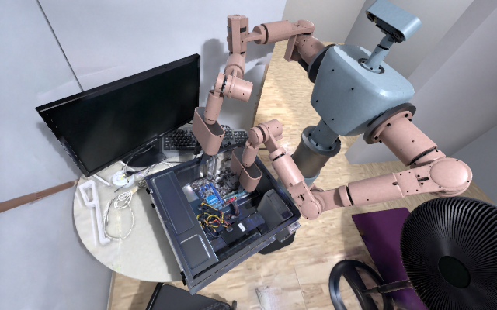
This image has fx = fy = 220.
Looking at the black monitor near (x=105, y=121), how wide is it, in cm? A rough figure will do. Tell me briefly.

I'd say 56cm.

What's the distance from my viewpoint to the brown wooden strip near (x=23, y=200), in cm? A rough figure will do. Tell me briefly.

That's 63cm.

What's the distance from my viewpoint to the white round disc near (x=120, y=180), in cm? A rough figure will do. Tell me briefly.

90cm or so.

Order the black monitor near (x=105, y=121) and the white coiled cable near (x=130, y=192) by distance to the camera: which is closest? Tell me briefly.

It's the black monitor.

